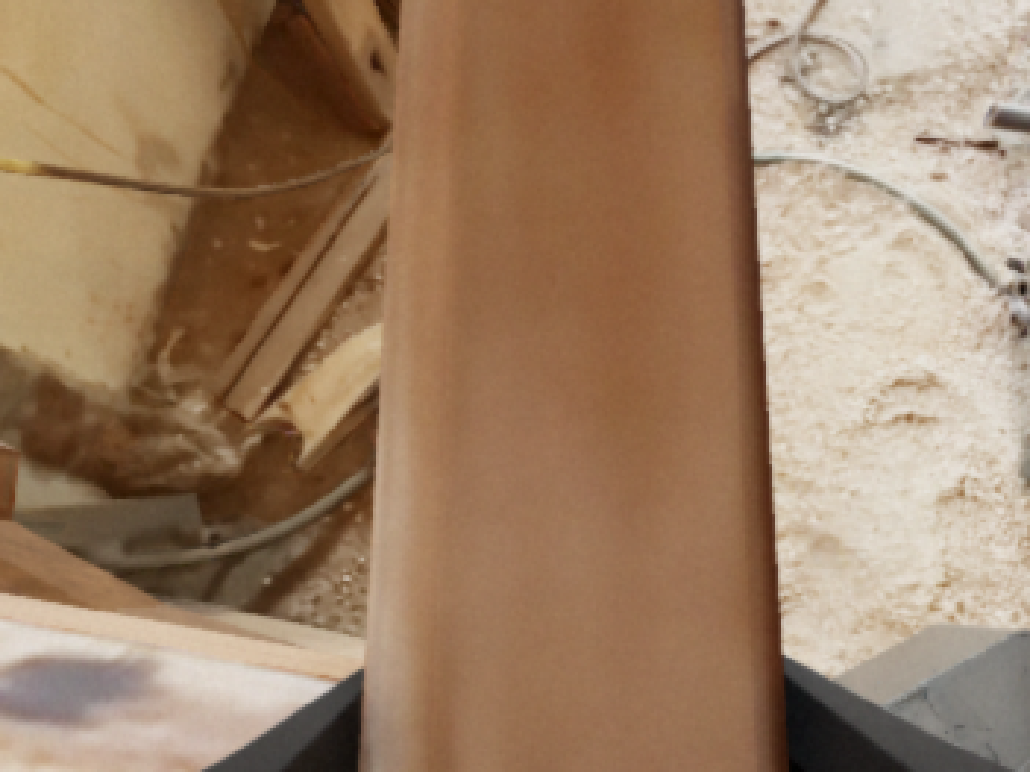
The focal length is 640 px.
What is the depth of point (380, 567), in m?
0.082
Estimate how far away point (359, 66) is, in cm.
111.0
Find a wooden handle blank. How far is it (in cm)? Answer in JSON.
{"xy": [532, 767], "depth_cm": 7.0}
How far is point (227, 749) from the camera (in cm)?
15.4
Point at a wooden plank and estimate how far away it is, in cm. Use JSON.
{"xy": [341, 248], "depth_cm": 117.6}
